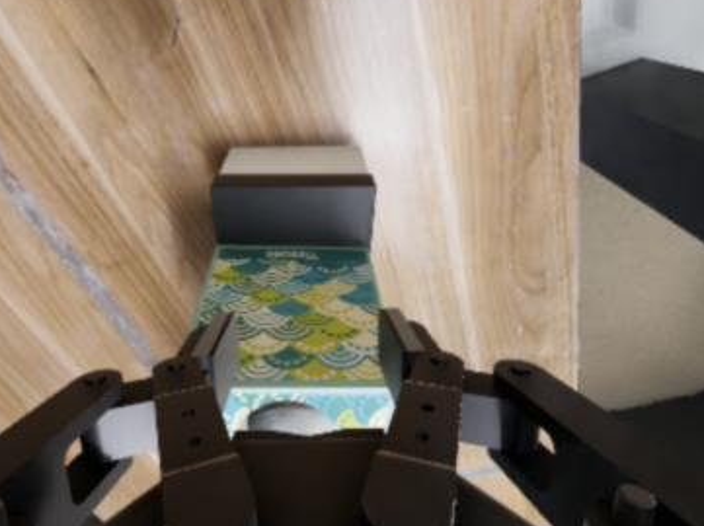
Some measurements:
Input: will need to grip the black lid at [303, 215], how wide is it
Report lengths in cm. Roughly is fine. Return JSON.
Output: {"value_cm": 5}
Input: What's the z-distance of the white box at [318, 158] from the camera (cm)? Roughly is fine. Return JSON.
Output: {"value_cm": 33}
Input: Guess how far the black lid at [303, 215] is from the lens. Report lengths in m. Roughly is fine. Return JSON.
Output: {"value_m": 0.30}
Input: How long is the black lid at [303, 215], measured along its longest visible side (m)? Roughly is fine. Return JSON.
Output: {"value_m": 0.11}
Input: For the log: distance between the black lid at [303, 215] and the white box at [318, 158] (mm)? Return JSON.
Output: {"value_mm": 59}
